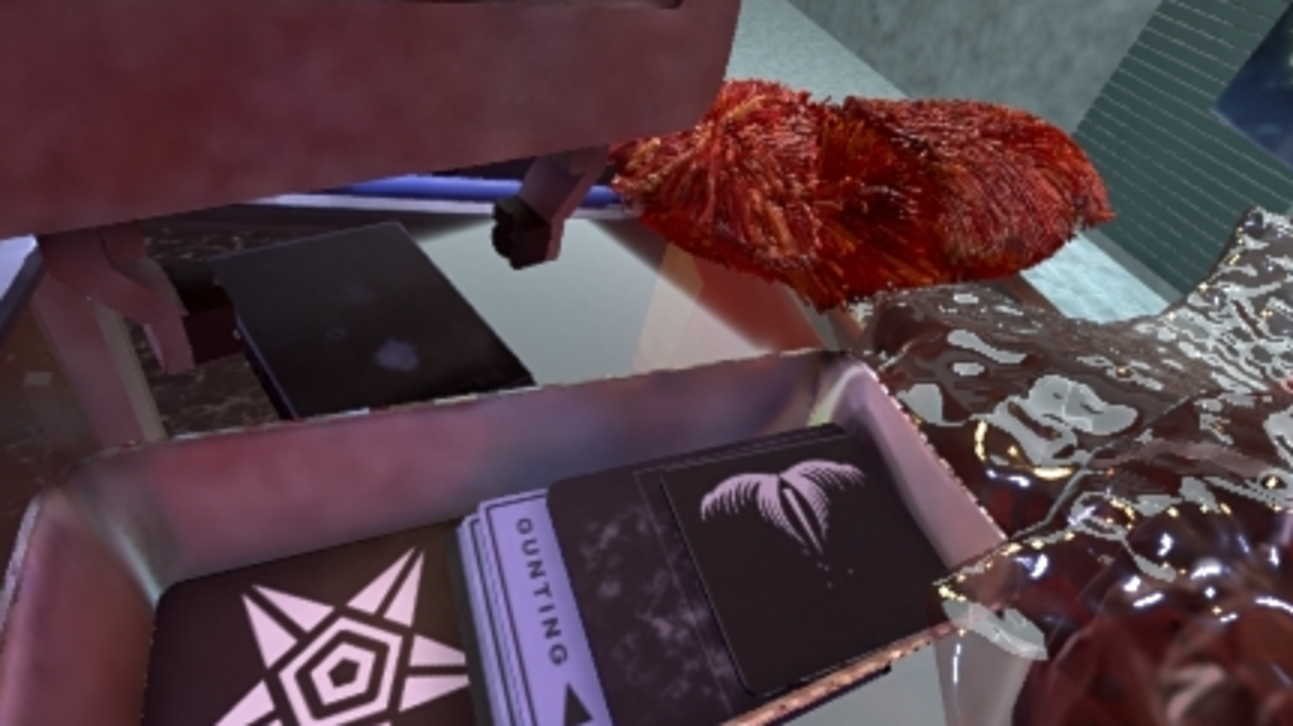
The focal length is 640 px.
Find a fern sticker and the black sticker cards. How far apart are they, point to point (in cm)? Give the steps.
Fern sticker: pixel (811, 517), depth ≈ 17.2 cm
Black sticker cards: pixel (586, 586), depth ≈ 14.3 cm
Offset in the image plane ≈ 5.6 cm
Depth offset = 17.2 − 14.3 = 2.9 cm
Straight-line distance = √(offset in the image plane² + depth offset²) = √(5.6² + 2.9²) = 6.3 cm
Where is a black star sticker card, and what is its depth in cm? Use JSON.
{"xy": [262, 691], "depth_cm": 12.7}
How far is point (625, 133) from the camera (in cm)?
18.2
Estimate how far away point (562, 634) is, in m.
0.138
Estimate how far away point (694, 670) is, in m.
0.136
